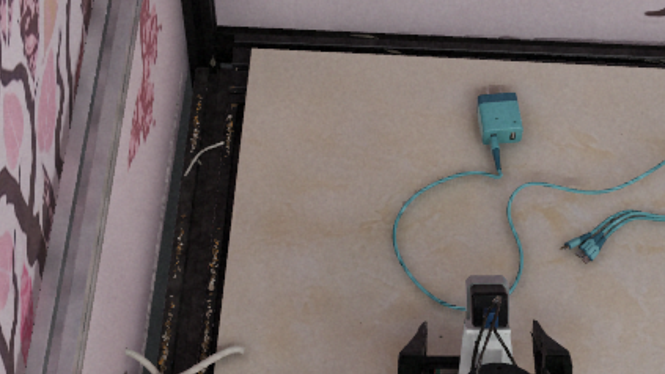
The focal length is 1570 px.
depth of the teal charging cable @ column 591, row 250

About 1.50 m.

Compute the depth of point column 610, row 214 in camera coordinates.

About 1.53 m.

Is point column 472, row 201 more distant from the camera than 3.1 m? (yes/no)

No.

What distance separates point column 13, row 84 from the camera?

About 0.92 m.

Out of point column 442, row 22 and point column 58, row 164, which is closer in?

Point column 58, row 164.

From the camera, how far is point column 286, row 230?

About 1.52 m.

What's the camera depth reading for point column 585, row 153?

About 1.56 m.

